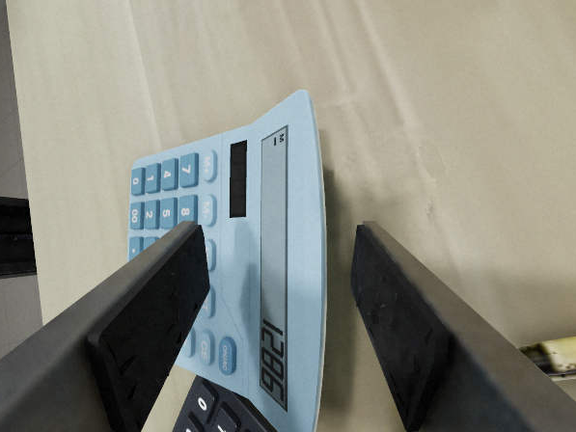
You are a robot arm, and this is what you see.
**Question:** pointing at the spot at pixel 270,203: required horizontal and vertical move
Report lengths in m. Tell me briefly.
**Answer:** Shift 0.004 m left and 0.013 m up.

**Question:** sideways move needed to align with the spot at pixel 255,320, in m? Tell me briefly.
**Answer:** 0.011 m left, approximately.

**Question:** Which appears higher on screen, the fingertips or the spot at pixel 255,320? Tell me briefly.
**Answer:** In the photo, the fingertips appear higher than the spot at pixel 255,320.

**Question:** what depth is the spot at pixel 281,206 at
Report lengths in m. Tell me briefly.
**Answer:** 0.085 m from the camera.

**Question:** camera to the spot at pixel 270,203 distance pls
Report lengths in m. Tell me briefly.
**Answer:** Somewhere near 0.091 m.

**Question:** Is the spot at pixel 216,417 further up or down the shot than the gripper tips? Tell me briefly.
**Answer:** The spot at pixel 216,417 is further down in the shot.

